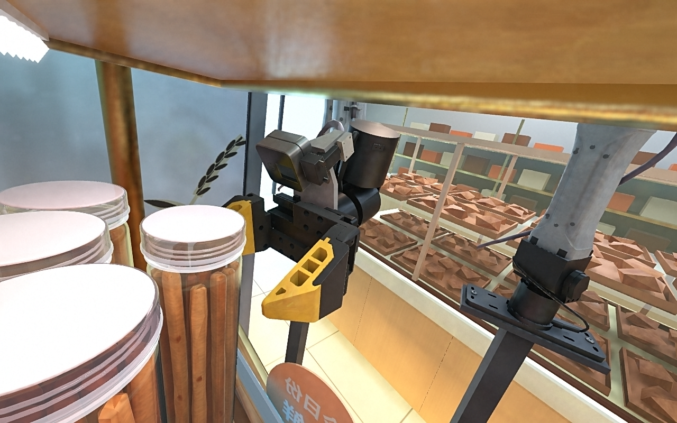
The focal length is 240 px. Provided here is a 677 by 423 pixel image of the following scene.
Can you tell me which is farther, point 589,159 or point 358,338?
point 358,338

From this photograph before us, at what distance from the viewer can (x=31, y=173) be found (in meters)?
0.388

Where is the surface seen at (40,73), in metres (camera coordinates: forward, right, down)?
(0.357, -0.439, -0.203)

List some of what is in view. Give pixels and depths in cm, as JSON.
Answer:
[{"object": "light blue label", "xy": [259, 397], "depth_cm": 19.8}]

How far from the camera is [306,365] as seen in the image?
140.6cm

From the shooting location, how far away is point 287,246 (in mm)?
254

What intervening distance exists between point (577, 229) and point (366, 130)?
13.16 inches

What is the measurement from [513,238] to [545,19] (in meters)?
0.512

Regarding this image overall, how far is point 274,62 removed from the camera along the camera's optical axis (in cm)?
11.1

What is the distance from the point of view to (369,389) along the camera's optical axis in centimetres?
134.3

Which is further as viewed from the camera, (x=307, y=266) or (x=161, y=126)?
(x=161, y=126)

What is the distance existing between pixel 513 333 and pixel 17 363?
548 millimetres

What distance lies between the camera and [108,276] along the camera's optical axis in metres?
0.093

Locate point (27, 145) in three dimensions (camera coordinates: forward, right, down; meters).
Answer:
(0.374, -0.481, -0.103)

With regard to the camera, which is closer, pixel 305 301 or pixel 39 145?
pixel 305 301

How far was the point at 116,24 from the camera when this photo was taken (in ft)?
0.316

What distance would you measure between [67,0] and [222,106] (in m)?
0.504

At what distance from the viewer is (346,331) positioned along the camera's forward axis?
1.500m
